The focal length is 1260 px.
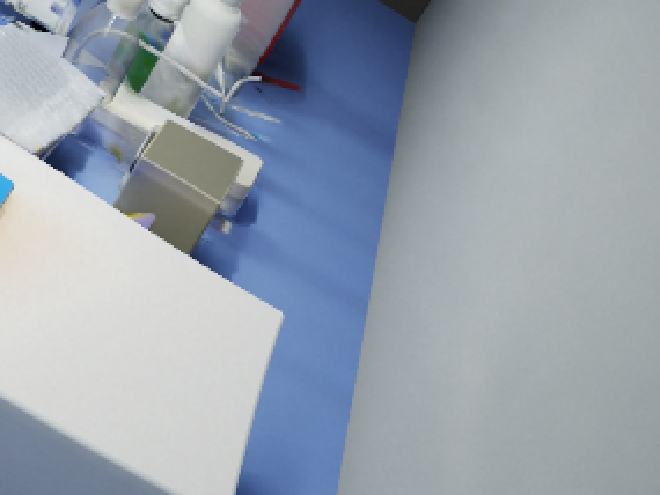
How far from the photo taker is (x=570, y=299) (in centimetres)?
67.2

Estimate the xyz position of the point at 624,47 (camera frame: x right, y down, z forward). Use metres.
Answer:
(0.188, -0.128, 0.842)

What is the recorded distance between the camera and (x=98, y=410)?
0.618 meters

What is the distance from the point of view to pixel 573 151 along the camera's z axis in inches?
32.16

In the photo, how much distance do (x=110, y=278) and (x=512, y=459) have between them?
25.1 centimetres

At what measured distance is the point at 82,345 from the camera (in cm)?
65.4

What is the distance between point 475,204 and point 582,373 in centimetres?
37.9

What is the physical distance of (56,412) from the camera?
59.8 cm

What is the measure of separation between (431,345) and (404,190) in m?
0.422

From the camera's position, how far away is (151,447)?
618 millimetres

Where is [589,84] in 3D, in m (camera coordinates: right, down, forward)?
(0.172, -0.108, 0.869)

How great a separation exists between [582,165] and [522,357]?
0.151 m

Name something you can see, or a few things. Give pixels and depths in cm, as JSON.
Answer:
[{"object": "white box", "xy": [5, 382], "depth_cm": 59.4}, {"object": "bubble wrap sheet", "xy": [5, 77], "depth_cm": 93.7}]

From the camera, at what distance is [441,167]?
45.85 inches

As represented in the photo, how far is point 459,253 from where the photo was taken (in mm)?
934
